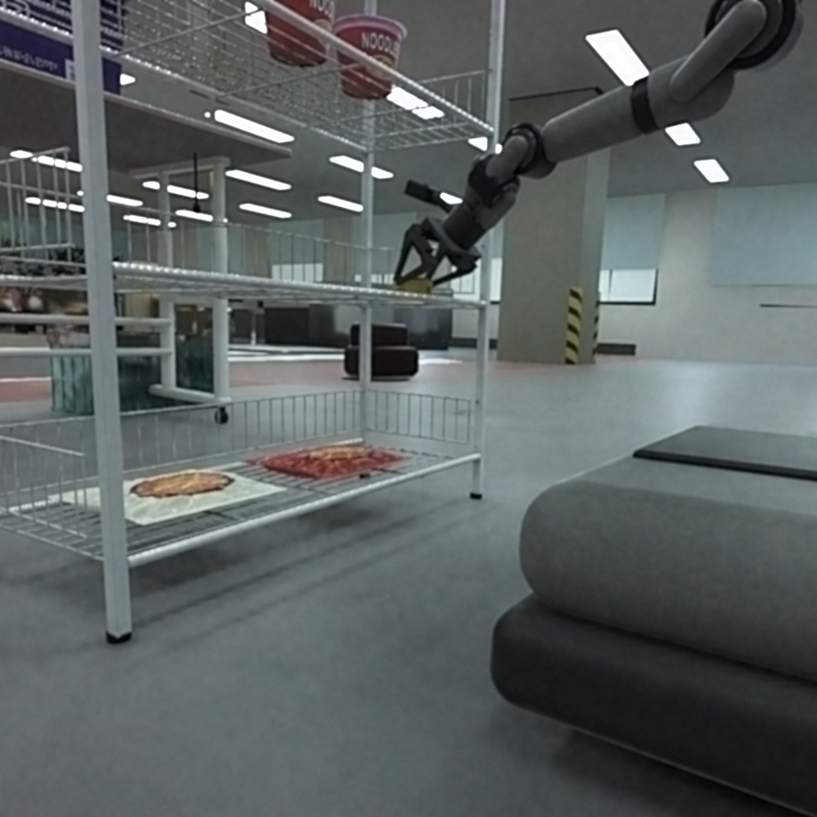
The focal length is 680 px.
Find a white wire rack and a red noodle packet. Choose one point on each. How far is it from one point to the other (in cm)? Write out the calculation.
White wire rack: at (94, 188), depth ~ 53.4 cm
Red noodle packet: at (309, 466), depth ~ 93.4 cm
Difference in the image plane ~ 24.7 cm
Depth difference = 93.4 - 53.4 = 40.0 cm
Total distance = sqrt(difference in the image plane**2 + depth difference**2) = sqrt(24.7**2 + 40.0**2) = 47.0 cm
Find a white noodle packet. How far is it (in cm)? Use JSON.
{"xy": [204, 485], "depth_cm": 77.9}
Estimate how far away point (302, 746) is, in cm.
46.5
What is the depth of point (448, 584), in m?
0.773
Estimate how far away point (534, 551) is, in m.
0.421
